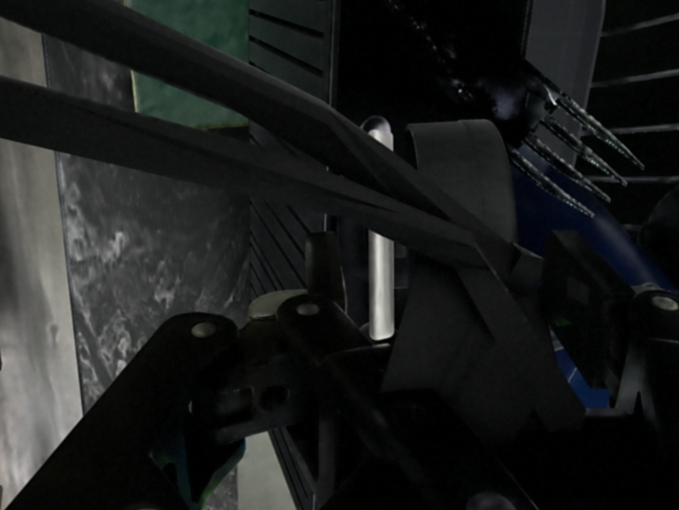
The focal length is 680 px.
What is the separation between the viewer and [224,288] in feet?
1.227

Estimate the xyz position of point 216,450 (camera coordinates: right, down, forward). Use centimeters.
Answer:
(-2.2, 3.5, 12.2)

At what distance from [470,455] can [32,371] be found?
52.76 inches

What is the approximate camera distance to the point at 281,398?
12.3cm

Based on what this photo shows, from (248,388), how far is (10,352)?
1273mm

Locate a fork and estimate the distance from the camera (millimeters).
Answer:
(485, 91), 202 millimeters

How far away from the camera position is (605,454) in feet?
0.303

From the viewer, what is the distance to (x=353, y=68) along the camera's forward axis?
29.0 cm

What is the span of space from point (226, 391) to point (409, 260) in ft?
0.316

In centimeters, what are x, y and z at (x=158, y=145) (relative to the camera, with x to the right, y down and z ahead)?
(-1.8, -1.1, 6.6)

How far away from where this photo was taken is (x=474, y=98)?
20.5 cm

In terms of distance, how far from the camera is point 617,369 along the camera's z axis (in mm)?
134

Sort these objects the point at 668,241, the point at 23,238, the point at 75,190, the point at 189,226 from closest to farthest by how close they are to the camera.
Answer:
the point at 668,241 → the point at 75,190 → the point at 189,226 → the point at 23,238

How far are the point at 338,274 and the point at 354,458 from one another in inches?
1.82

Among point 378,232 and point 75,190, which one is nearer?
point 378,232

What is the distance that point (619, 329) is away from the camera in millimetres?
128

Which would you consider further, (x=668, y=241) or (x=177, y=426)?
(x=668, y=241)

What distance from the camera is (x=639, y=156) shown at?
0.422 m
